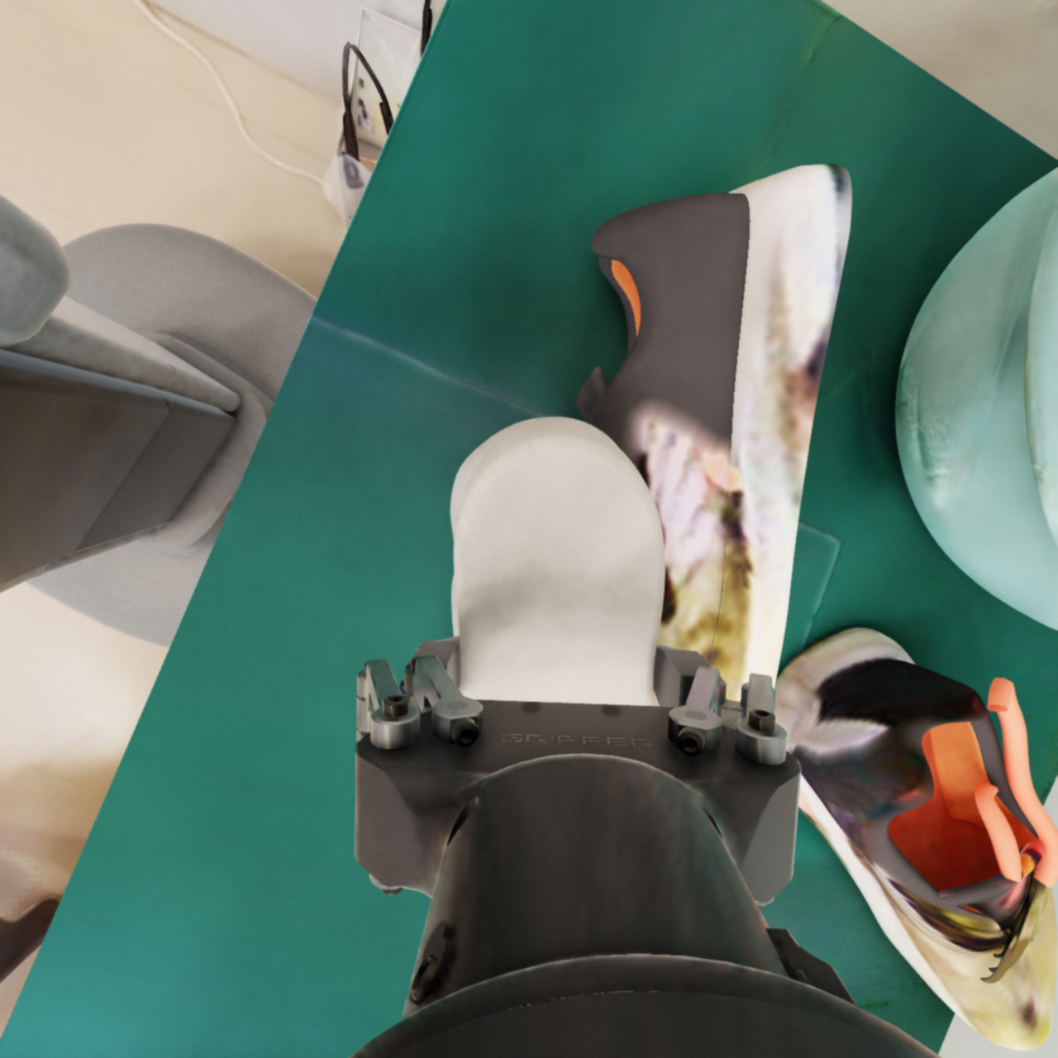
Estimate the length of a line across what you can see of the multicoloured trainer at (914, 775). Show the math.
Physical size ≈ 29.3 cm
Endpoints: (870, 629), (996, 1043)
Size in pixels = √((996 − 870)² + (1043 − 629)²) = 433 px
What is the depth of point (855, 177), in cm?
35.4
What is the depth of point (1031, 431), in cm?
22.5
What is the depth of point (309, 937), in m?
0.324
